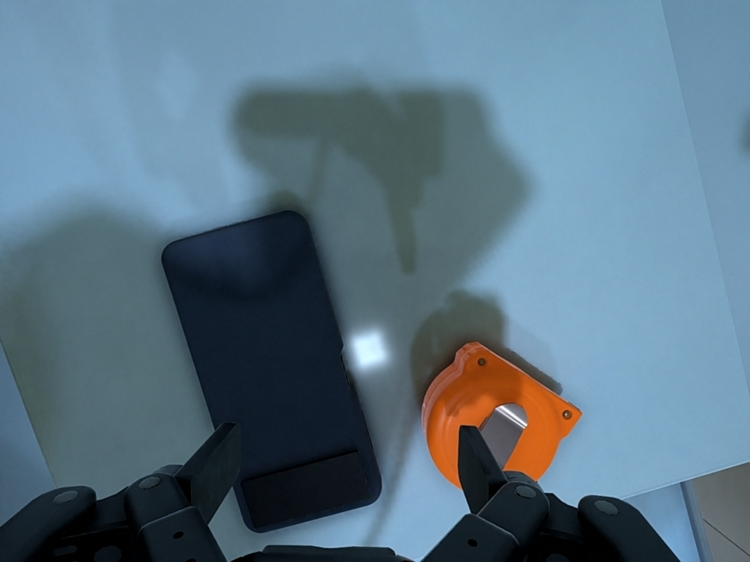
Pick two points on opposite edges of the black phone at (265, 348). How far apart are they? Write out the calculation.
True size ≈ 16.5 cm
Endpoints: (230, 225), (314, 519)
Size in the image = sqrt((314 - 230)^2 + (519 - 225)^2) = 306 px
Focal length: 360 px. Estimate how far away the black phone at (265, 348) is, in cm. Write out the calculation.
Distance = focal length * true size / size in the image = 360 * 16.5 / 306 = 19.4 cm
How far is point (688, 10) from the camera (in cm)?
22.0
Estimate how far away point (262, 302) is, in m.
0.192
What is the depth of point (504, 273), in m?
0.204
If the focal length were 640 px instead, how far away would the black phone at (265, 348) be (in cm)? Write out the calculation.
Distance = focal length * true size / size in the image = 640 * 16.5 / 306 = 34.5 cm
